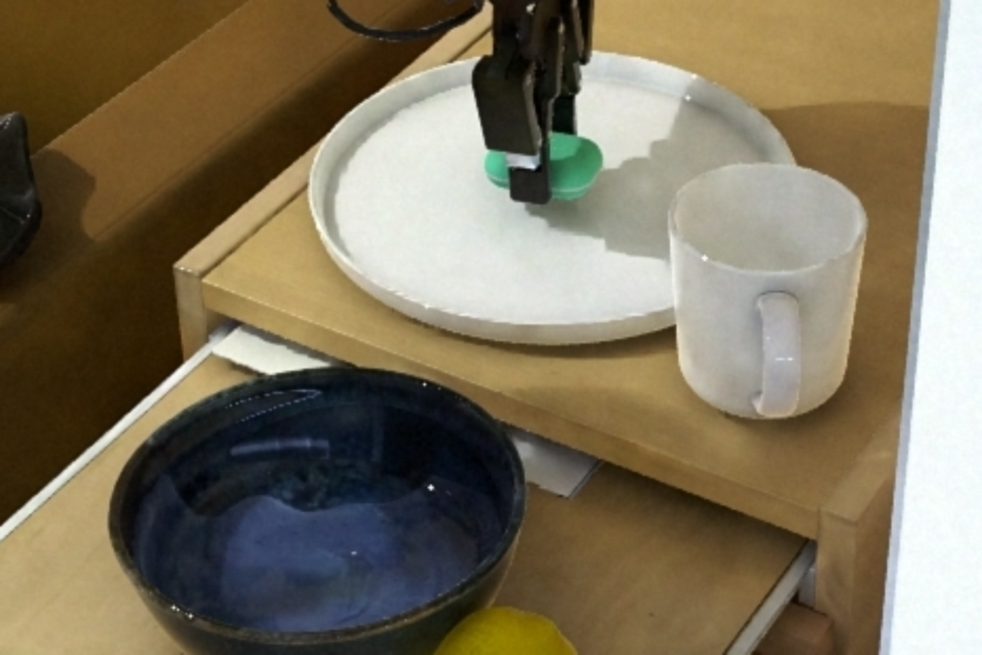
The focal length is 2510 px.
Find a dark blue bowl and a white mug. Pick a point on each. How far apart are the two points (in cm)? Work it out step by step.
Dark blue bowl: at (293, 493), depth ≈ 120.6 cm
White mug: at (736, 338), depth ≈ 116.5 cm
Difference in the image plane ≈ 22.1 cm
Depth difference = 120.6 - 116.5 = 4.1 cm
Straight-line distance = sqrt(difference in the image plane^2 + depth difference^2) = sqrt(22.1^2 + 4.1^2) = 22.5 cm
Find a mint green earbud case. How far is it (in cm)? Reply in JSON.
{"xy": [582, 152], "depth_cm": 132.6}
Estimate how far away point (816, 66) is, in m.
1.472
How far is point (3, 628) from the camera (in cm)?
116.3
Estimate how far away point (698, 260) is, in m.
1.154
